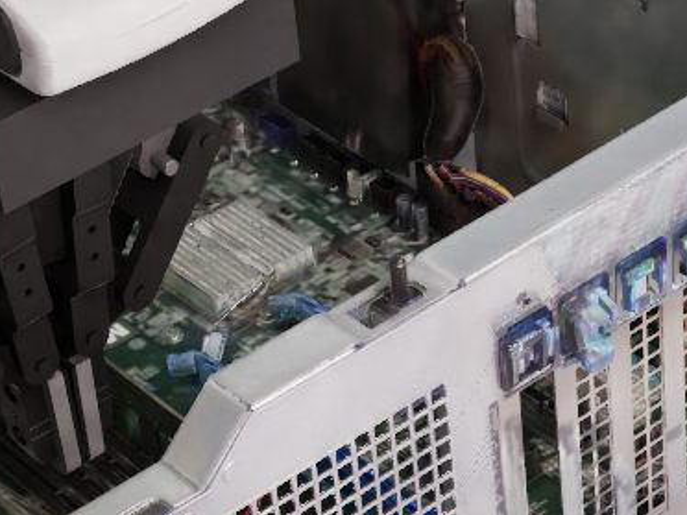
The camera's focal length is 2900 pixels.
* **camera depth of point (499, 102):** 37.4 inches
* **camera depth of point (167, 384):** 36.4 inches
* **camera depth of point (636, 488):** 32.7 inches
